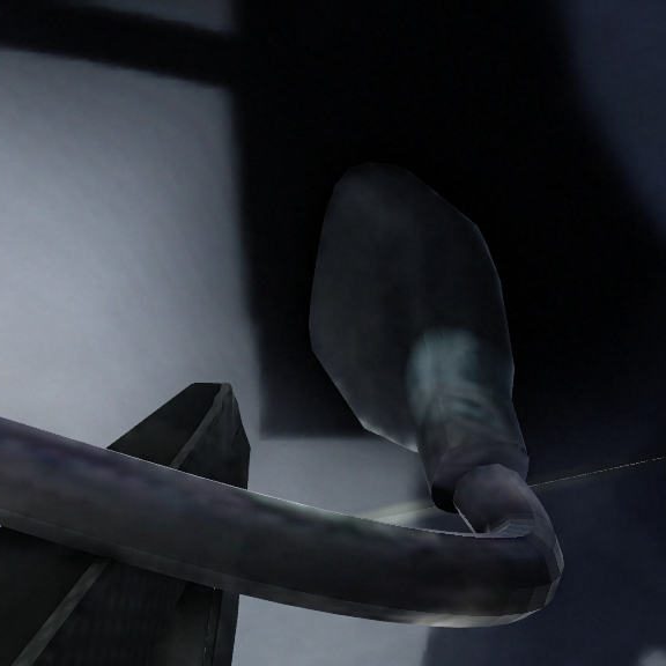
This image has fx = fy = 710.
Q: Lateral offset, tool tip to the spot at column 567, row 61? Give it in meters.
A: Right by 0.013 m
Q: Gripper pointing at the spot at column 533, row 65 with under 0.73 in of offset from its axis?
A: No
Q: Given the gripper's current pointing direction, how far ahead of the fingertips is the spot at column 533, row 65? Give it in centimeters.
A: 2.4 cm
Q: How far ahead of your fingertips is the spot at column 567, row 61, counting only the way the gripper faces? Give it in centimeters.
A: 2.4 cm
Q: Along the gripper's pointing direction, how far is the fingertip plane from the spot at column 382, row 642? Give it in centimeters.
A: 2.0 cm
